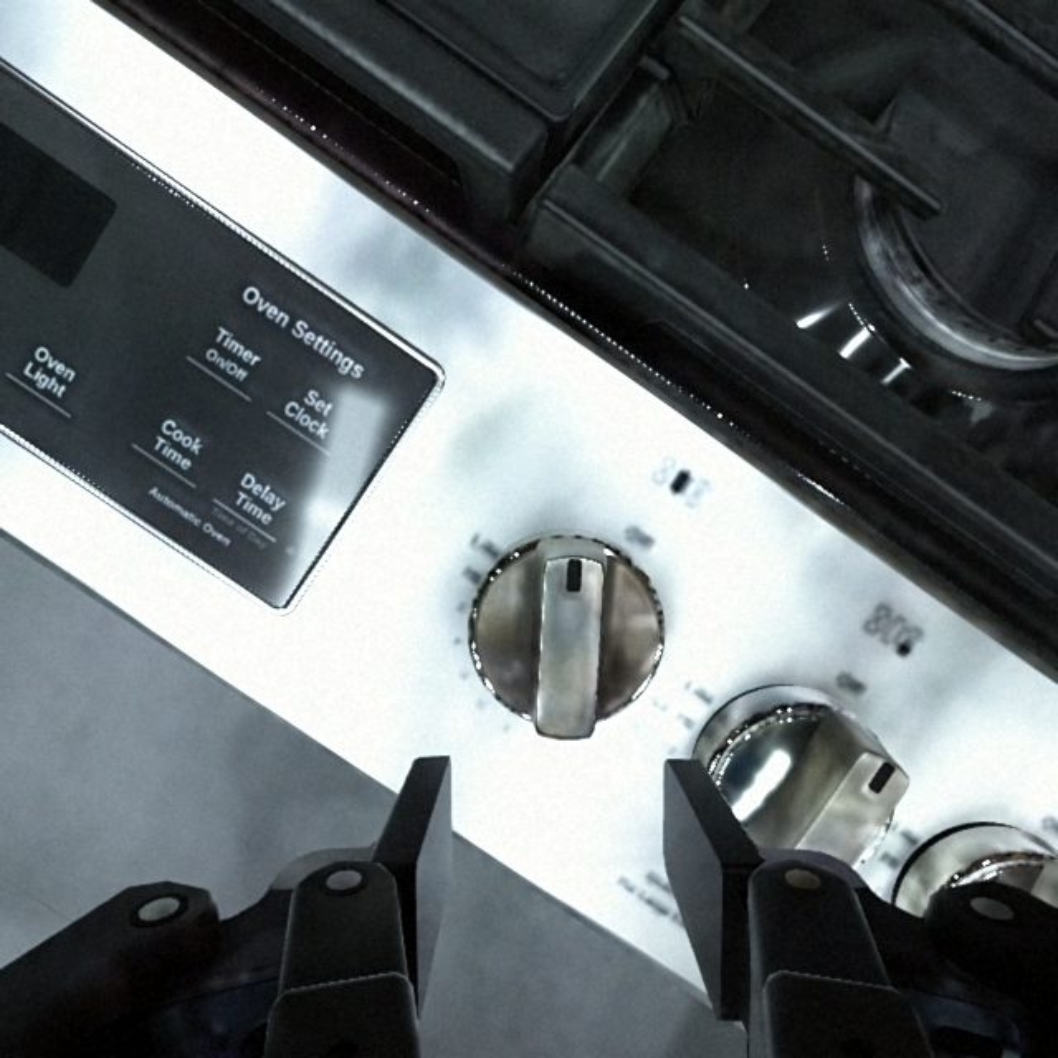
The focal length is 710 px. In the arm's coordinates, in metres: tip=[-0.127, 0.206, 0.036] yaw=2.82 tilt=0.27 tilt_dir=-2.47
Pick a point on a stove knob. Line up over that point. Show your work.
Stove knob: pixel (539, 627)
Going straight down, the gripper lands at: (511, 747)
Gap right in the image ≈ 0.001 m
Gap up in the image ≈ 0.032 m
Image right, in the arm's axes = (cos(yaw), sin(yaw)) = (cos(2.82), sin(2.82)) = (-0.949, 0.316)
Image up, in the arm's axes = (-sin(yaw), cos(yaw)) = (-0.316, -0.949)
Move = gap right * image right + gap up * image up = 0.001 * (-0.949, 0.316) + 0.032 * (-0.316, -0.949) = (-0.011, -0.030) m
Goal = tip + move = (-0.127, 0.206) + (-0.011, -0.030) = (-0.138, 0.176) m
Length of the move = sqrt((-0.011)^2 + (-0.030)^2) = 0.032 m
Lined up already (within 0.02 m)? 0.032 >= 0.02, so no
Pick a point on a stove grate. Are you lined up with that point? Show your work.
Stove grate: pixel (604, 166)
Going straight down, the gripper lands at: (511, 747)
Gap right in the image ≈ 0.020 m
Gap up in the image ≈ 0.152 m
Image right, in the arm's axes = (cos(yaw), sin(yaw)) = (cos(2.82), sin(2.82)) = (-0.949, 0.316)
Image up, in the arm's axes = (-sin(yaw), cos(yaw)) = (-0.316, -0.949)
Move = gap right * image right + gap up * image up = 0.020 * (-0.949, 0.316) + 0.152 * (-0.316, -0.949) = (-0.067, -0.138) m
Goal = tip + move = (-0.127, 0.206) + (-0.067, -0.138) = (-0.194, 0.068) m
Length of the move = sqrt((-0.067)^2 + (-0.138)^2) = 0.153 m
Lined up (within 0.02 m)? 0.153 >= 0.02, so no
